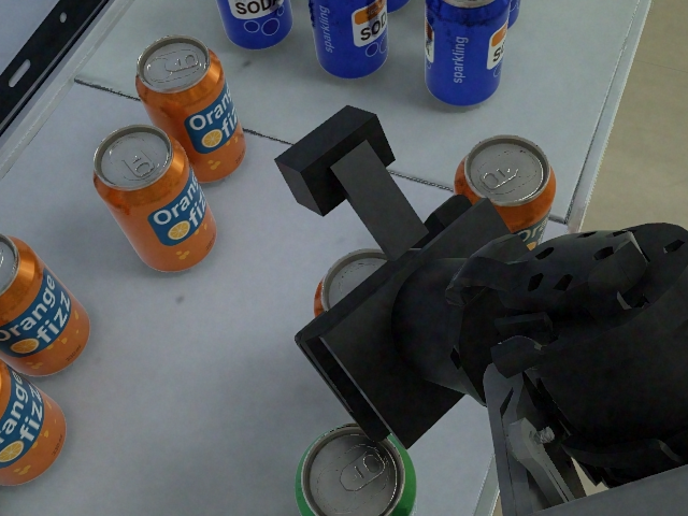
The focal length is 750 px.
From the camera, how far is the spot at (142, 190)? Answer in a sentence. It's roughly 50.0 cm from the lens.
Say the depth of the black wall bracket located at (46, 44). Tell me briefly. Close to 72.1 cm.
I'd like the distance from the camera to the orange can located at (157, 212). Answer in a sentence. The depth is 51.4 cm.
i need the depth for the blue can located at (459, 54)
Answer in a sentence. It's roughly 58.9 cm from the lens.
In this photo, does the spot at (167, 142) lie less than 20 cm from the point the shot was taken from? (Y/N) N.
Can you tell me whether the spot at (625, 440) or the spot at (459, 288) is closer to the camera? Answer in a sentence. I'd say the spot at (625, 440).
